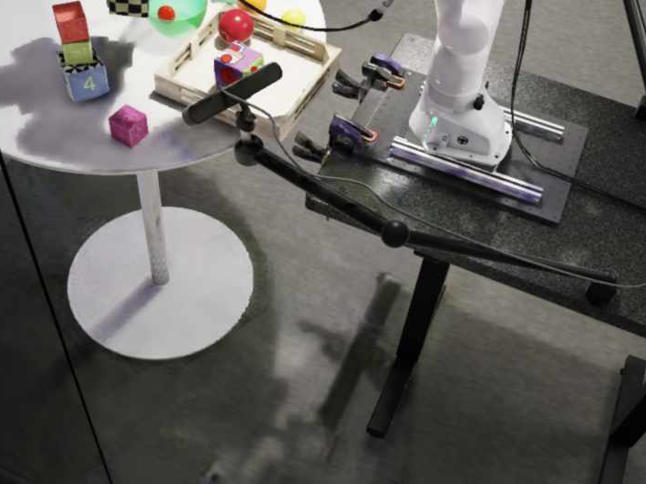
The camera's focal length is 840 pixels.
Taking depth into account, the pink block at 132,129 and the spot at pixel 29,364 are 1.2 m apart.
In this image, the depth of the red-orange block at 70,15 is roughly 1.6 m.
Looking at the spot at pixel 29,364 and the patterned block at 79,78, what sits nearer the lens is the patterned block at 79,78.
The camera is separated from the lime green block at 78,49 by 1.7 m.
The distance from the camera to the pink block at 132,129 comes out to 1.7 m.
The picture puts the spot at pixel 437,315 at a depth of 2.8 m.
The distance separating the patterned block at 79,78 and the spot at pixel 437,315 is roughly 1.5 m.
